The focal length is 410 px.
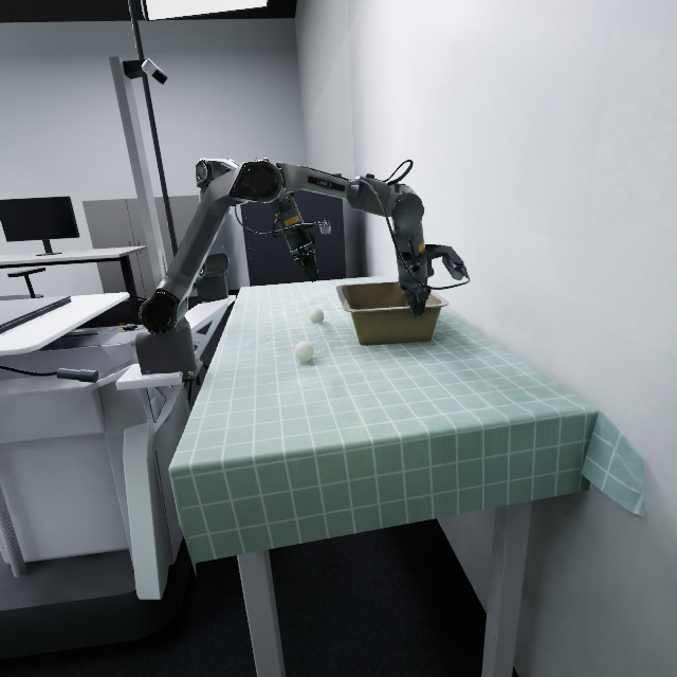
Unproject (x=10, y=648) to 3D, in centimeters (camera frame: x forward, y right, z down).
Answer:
(95.9, -76.6, 72.4)

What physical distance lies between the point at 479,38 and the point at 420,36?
1.246 ft

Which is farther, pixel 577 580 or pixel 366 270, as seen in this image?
pixel 366 270

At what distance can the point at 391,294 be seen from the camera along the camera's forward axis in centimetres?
114.4

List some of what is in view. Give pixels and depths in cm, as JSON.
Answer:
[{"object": "brown bin", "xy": [388, 306], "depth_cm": 114.7}]

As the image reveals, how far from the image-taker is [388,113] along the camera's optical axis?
4.889ft

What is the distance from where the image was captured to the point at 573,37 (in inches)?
23.00

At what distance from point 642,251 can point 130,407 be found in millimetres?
1011

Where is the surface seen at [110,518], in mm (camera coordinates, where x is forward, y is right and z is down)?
(1049, -581, 460)

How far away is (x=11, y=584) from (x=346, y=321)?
1.055m

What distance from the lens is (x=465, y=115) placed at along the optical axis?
0.920 m

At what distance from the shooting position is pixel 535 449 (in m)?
0.602

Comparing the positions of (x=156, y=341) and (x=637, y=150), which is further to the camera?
(x=156, y=341)

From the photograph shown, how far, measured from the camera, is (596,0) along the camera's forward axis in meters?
0.540

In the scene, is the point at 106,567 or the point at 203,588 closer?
the point at 106,567

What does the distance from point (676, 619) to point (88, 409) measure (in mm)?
1092

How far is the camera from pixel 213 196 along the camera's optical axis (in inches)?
26.62

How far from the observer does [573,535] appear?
0.691 m
